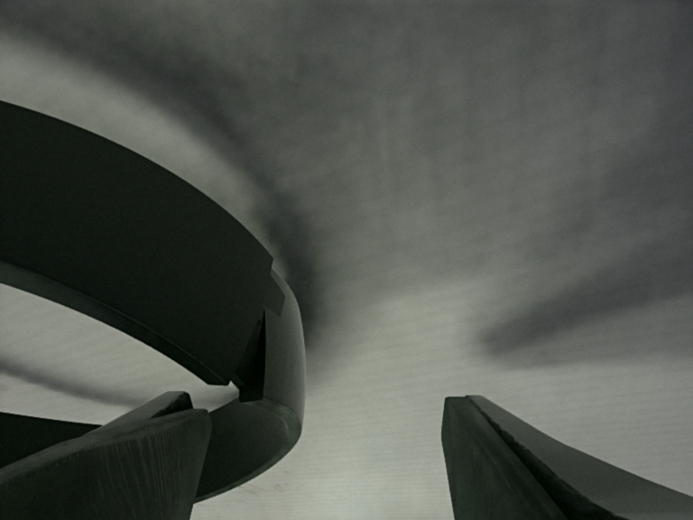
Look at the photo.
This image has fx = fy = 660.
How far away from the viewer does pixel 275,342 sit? Somewhere near 113mm.
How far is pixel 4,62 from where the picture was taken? Roughly 100mm.
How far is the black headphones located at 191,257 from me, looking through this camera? That's 97mm.
